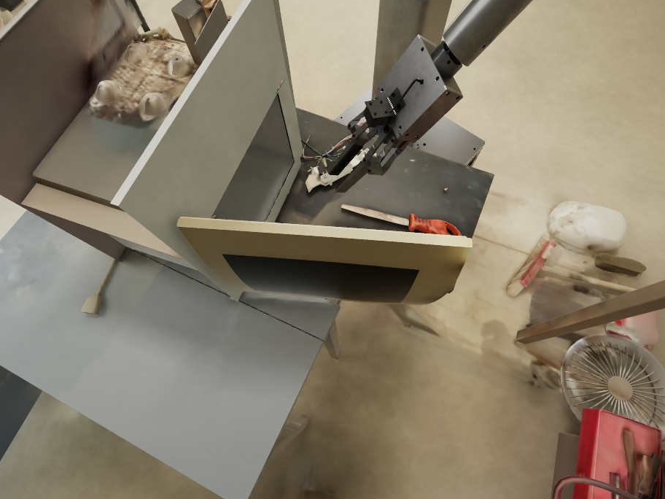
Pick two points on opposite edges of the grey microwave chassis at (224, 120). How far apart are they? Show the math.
Actual size: about 36.4 cm
Endpoints: (150, 254), (281, 20)
Size in the image = sqrt((281 - 150)^2 + (254 - 20)^2) = 268 px
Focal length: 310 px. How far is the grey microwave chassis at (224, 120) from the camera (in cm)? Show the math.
Distance from the camera = focal length * actual size / size in the image = 310 * 36.4 / 268 = 42.1 cm
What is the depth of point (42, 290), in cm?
60.4
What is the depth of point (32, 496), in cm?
119.4
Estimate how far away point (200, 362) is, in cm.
55.3
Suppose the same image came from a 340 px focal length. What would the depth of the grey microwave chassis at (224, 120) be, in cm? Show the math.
Distance from the camera = focal length * actual size / size in the image = 340 * 36.4 / 268 = 46.2 cm
